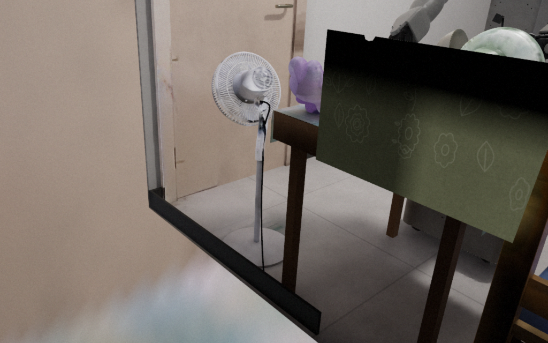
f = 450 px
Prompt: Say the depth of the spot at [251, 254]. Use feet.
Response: Around 6.5 ft.

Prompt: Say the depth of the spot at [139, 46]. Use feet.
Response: Around 6.7 ft.

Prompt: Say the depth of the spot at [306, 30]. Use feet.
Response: Around 8.9 ft.

